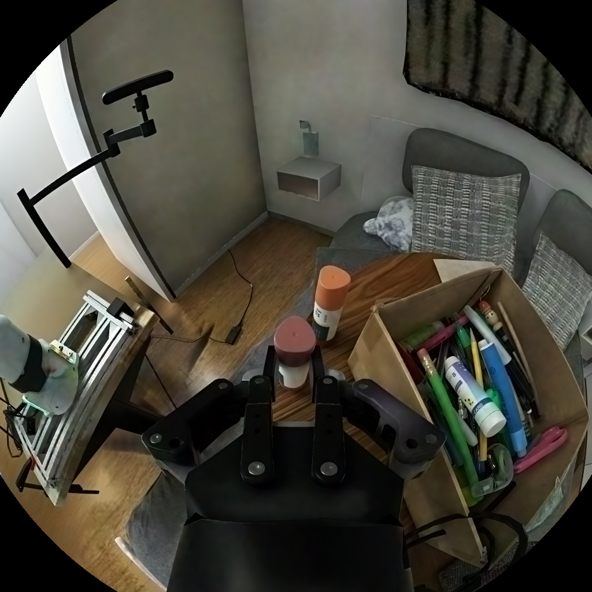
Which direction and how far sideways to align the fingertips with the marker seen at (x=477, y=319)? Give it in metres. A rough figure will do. I'd say 0.20 meters to the right.
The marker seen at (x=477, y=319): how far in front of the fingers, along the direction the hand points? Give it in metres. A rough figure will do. Approx. 0.04 meters.
